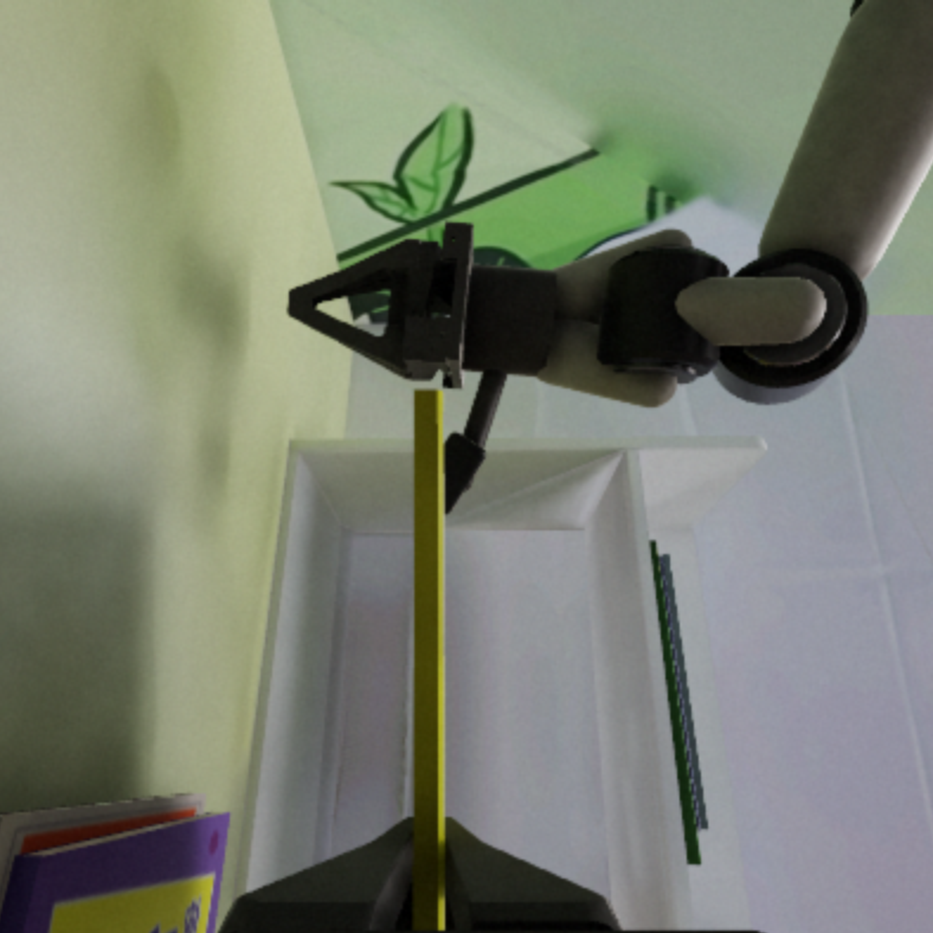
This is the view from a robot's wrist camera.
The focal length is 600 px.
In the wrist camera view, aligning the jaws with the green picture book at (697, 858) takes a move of 6 in right and 5 in down.
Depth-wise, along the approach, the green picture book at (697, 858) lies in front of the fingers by 9 in.
